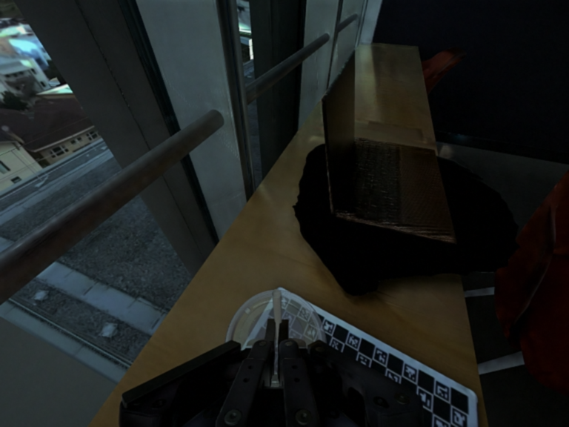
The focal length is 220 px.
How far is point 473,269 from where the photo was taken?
0.376 meters

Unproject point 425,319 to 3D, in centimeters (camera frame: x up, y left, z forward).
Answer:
(-17.2, -22.8, 34.9)

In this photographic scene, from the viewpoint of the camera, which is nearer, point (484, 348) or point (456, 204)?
point (456, 204)

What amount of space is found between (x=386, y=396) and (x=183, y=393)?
92 millimetres

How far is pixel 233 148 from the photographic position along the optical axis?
0.514m

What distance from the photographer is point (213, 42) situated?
36.7 cm

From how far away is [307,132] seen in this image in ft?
2.512

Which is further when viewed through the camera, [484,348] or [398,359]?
[484,348]

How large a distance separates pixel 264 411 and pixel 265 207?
437 mm

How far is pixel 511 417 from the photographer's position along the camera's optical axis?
812 millimetres

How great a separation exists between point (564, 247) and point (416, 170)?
74.2cm

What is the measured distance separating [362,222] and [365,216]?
0.015m

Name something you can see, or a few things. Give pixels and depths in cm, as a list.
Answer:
- chair [434,78]: 138.2 cm
- black bag [495,224]: 44.4 cm
- laptop [393,197]: 46.9 cm

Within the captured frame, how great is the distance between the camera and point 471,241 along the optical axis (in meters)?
0.409

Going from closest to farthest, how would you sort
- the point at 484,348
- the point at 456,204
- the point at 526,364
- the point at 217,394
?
the point at 217,394, the point at 456,204, the point at 526,364, the point at 484,348

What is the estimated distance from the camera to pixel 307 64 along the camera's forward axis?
4.066 ft

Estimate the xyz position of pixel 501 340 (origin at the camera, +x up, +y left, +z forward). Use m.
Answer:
(-0.579, -0.988, 0.985)

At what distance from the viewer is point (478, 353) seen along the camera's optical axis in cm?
95.1
